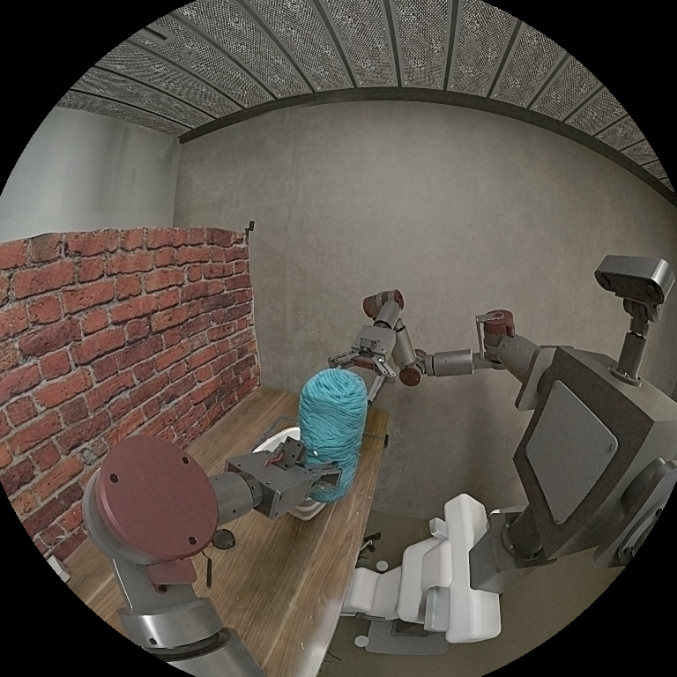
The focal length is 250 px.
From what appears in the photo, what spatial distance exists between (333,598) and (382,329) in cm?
69.2

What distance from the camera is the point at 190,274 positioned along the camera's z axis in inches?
31.85

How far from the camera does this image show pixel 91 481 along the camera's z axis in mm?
78

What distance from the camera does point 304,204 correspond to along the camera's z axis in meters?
1.05

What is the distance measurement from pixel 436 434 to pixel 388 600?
2.795ft

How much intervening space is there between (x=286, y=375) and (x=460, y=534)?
1.09 meters

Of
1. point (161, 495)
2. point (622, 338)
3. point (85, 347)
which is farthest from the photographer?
point (622, 338)

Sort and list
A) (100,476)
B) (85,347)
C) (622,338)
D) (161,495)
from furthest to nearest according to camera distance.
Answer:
1. (622,338)
2. (85,347)
3. (161,495)
4. (100,476)

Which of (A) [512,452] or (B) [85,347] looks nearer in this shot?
(B) [85,347]

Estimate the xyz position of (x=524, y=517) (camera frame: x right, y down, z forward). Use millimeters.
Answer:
(390, 373, 331)

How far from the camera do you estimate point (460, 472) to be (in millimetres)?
1216

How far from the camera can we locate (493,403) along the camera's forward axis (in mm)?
1069

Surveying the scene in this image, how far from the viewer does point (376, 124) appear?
85.7 centimetres

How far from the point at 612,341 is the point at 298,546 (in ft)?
5.59

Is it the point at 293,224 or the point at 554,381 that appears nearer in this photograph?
the point at 554,381

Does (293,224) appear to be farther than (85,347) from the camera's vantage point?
Yes

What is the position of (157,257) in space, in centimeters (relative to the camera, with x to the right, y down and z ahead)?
(-58.7, -26.1, 64.5)

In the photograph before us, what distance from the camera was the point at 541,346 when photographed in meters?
0.41

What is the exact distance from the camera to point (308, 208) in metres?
1.06

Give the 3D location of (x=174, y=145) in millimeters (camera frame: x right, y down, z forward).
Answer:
(-1055, -1243, 1050)

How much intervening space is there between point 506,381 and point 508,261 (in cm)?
56.2

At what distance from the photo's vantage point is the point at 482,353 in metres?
0.68

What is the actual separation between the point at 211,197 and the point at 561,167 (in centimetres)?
185.6
